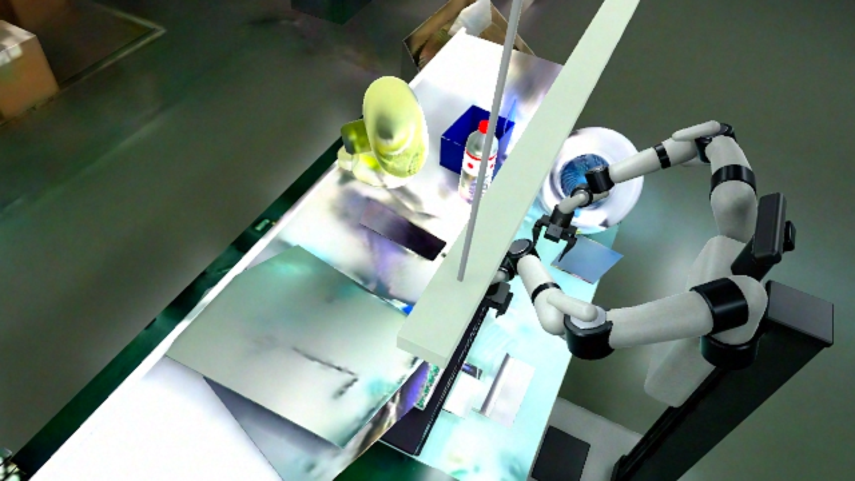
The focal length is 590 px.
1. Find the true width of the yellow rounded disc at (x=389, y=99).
About 0.19 metres across.
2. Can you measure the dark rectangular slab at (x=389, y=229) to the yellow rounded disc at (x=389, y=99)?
Close to 0.27 metres.
